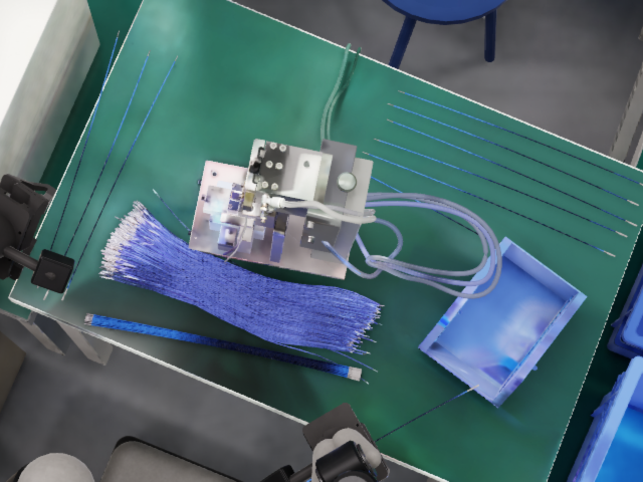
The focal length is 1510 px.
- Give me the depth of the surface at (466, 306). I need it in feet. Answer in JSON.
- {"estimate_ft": 6.6}
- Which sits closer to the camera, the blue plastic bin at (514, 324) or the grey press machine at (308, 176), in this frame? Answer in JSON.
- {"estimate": "grey press machine"}
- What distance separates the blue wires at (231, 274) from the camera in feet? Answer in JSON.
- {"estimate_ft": 6.6}
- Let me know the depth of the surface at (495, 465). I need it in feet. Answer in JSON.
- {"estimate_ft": 6.5}
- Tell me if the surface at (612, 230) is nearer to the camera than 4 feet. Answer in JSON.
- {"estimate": false}
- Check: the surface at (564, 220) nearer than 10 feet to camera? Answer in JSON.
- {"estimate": true}
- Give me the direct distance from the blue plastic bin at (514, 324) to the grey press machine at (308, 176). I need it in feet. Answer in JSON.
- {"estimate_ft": 1.5}
